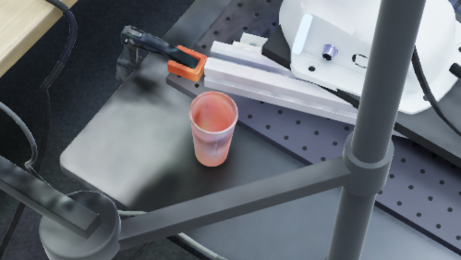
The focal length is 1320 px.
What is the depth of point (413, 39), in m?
1.01
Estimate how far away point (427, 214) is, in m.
1.48
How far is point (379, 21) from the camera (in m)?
1.00
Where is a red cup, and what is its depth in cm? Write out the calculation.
Location: (213, 107)
Opposite edges: (192, 129), (233, 129)
Apparent span = 233 − 192 = 41 px
Real span ≈ 4.6 cm
Depth = focal length × real span / apparent span = 1320 × 4.6 / 41 = 148.1 cm
